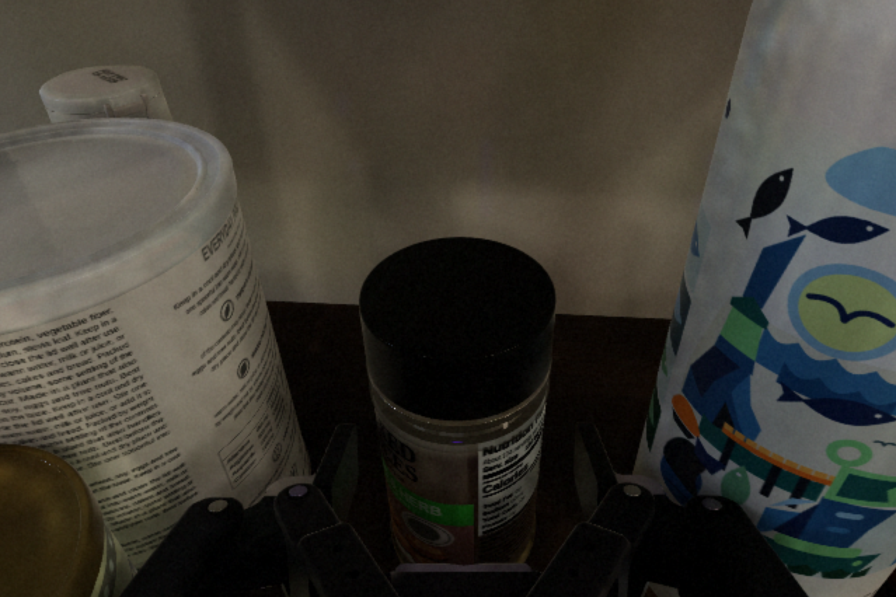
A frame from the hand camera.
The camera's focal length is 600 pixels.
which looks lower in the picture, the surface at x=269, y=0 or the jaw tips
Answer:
the jaw tips
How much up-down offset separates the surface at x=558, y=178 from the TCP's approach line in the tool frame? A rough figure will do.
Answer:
0.07 metres up
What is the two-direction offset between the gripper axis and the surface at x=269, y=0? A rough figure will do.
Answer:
0.12 metres to the left / 0.18 metres up
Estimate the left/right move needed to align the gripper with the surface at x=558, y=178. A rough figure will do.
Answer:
0.06 metres to the right
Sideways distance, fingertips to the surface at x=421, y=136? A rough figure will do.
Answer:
0.03 metres to the left
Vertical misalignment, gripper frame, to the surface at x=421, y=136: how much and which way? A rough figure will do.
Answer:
0.10 metres up
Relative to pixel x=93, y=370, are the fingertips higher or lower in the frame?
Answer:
lower
